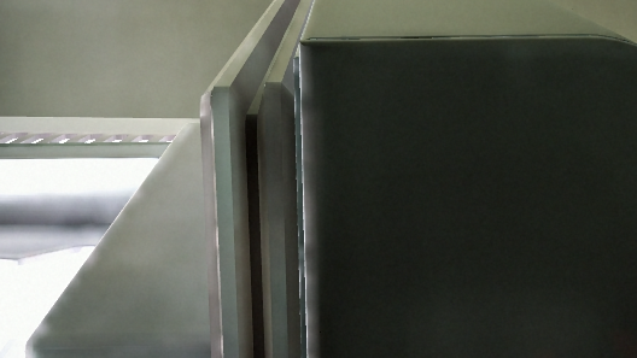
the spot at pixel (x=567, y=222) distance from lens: 130 millimeters
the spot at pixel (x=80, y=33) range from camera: 860 millimeters
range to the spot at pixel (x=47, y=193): 432 millimeters
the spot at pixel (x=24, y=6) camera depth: 856 millimeters
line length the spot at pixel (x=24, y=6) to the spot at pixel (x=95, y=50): 64 millimeters
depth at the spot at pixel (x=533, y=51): 125 millimeters
